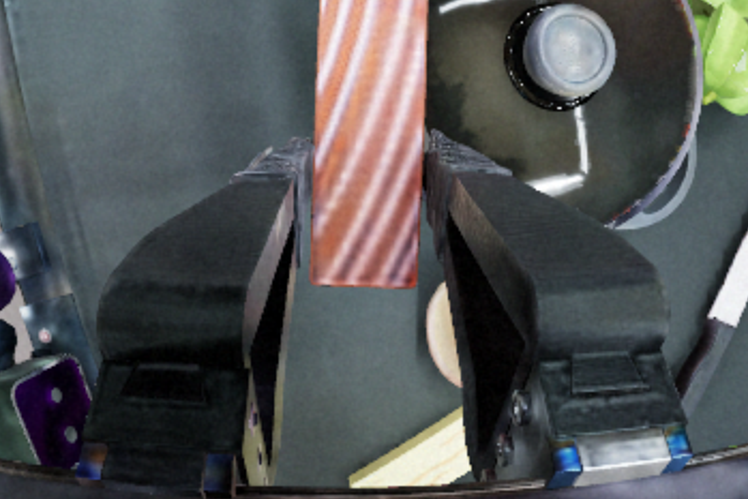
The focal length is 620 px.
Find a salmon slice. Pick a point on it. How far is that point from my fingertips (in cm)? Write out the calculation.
Where the fingertips would meet: pixel (367, 150), depth ≈ 15.0 cm
Salmon slice: pixel (369, 84), depth ≈ 14.2 cm
Ahead = object depth − fingertip depth = 14.2 − 15.0 = -0.8 cm
Right of the fingertips ≈ 0.0 cm
Down from the fingertips ≈ -1.5 cm
Straight-line distance = √(ahead² + right² + down²) = √((-0.8)² + 0.0² + (-1.5)²) = 1.7 cm
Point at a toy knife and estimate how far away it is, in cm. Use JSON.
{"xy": [697, 373], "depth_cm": 24.4}
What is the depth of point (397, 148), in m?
0.142
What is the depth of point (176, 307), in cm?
7.4
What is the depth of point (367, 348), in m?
0.252
